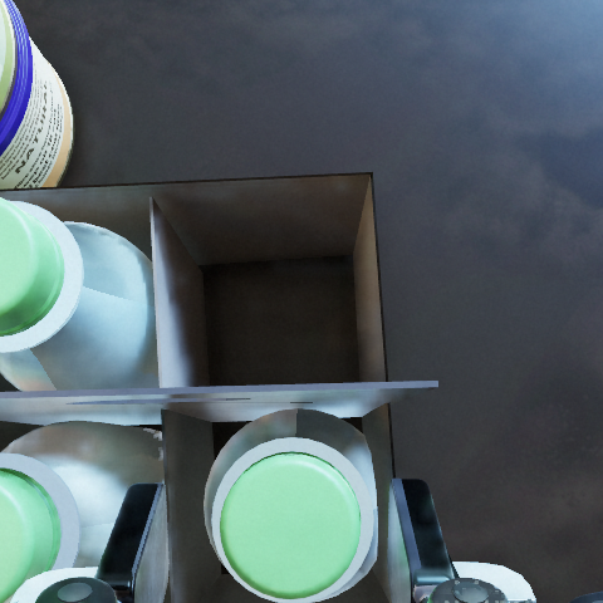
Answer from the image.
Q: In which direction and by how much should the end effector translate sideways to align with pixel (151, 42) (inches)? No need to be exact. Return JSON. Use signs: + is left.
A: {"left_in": 2}
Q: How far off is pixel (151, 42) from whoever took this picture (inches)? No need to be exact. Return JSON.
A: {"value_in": 14}
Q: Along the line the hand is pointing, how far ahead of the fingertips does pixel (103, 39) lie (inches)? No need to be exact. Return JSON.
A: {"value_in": 8}
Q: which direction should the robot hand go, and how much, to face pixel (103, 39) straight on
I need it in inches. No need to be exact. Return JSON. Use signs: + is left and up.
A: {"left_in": 3, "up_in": 4}
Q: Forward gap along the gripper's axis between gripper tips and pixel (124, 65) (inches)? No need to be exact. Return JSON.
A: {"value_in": 8}
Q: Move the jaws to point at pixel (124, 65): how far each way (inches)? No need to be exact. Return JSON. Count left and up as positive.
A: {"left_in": 2, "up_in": 3}
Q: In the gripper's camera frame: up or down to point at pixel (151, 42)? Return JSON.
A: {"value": "up"}
